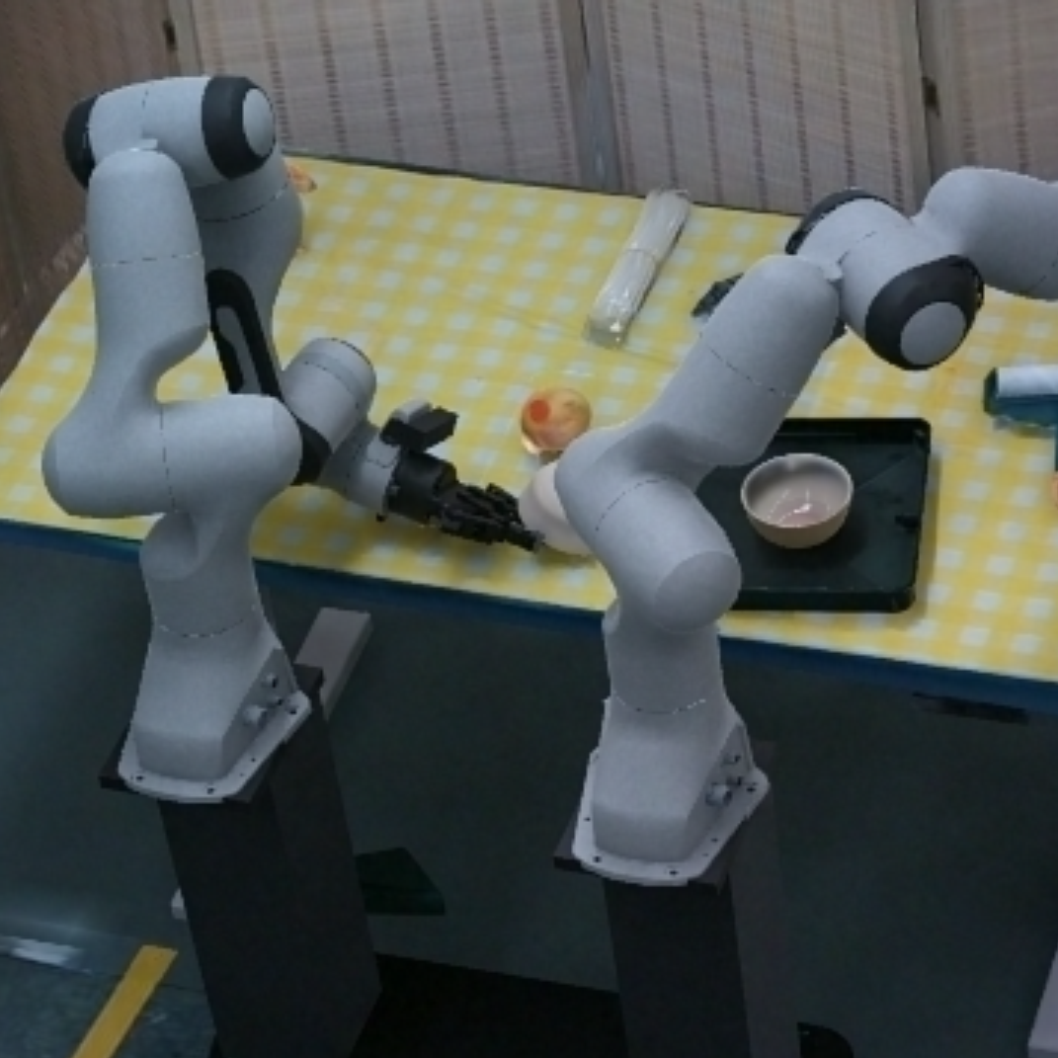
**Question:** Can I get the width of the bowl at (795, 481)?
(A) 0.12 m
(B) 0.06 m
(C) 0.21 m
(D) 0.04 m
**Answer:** A

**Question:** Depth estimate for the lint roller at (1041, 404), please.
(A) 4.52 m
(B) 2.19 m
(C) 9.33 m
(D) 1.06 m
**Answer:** A

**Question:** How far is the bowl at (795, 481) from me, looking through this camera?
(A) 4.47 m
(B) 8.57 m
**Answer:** A

